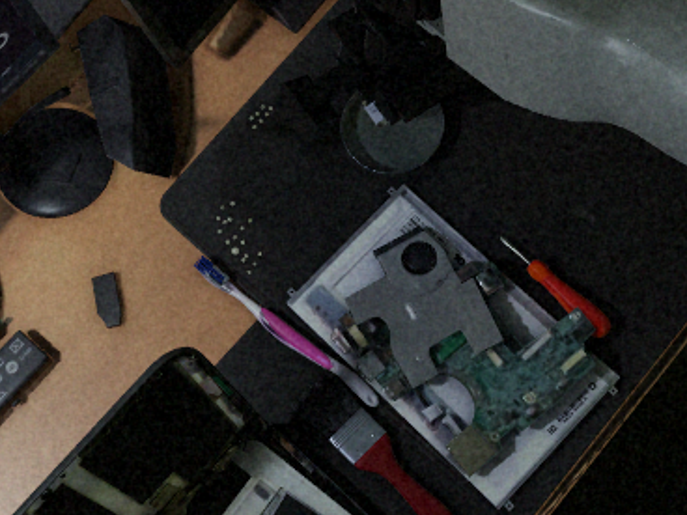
**I need to know which is nearer the camera, the green laptop motherboard @ [508, 375] or the spot at pixel [559, 34]. Reply in plain English.**
That would be the spot at pixel [559, 34].

**Find the real distance, not the image one, between the spot at pixel [648, 502] and the green laptop motherboard @ [508, 375]. Reply in plain English.**
Roughly 788 millimetres in a straight line.

**At what distance from the camera does the spot at pixel [271, 493] appear? Reply in plain English.**
Looks like 853 millimetres.

